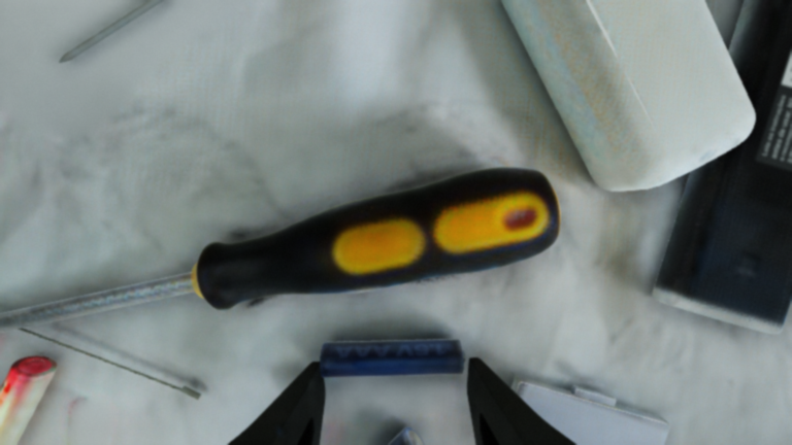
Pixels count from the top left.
Q: Tell me how far the end effector's fingertips are from the small black screwdriver at x=106, y=32.
A: 138 mm.
Q: How far must the jaws travel forward to reach the level of pixel x=758, y=44?
A: 27 mm.
Q: From the camera, how far is pixel x=721, y=186?
A: 96 mm.
Q: How far sideways must you move the gripper to be aligned with pixel x=758, y=44?
A: Right: 105 mm.
Q: Please say distance from gripper finger tip until pixel x=752, y=66.
A: 139 mm.
Q: In the left-right direction, how far is pixel x=721, y=186 from the fingers?
A: Right: 95 mm.
